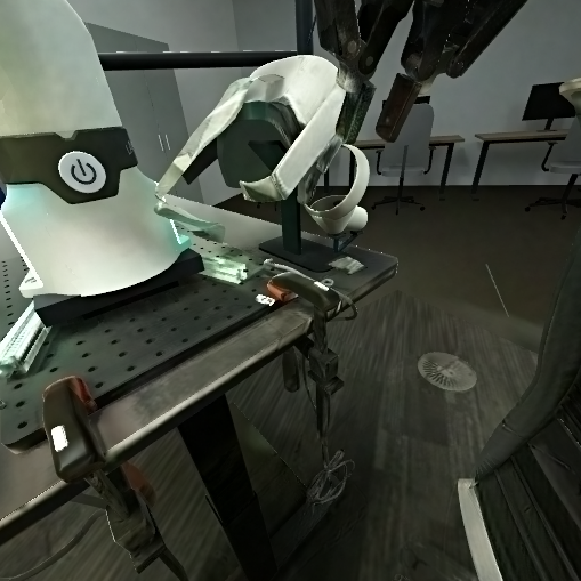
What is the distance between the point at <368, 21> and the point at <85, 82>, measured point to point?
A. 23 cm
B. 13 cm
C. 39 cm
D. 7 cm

A

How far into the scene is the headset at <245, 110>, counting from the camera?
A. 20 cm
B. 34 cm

B

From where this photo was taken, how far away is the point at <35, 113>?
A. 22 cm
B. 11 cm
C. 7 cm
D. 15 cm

A

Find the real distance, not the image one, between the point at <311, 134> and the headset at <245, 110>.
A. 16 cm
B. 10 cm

B

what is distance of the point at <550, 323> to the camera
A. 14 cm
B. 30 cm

B

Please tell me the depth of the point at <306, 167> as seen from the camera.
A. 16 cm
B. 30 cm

B

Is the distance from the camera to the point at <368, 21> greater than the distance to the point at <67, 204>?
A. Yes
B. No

B

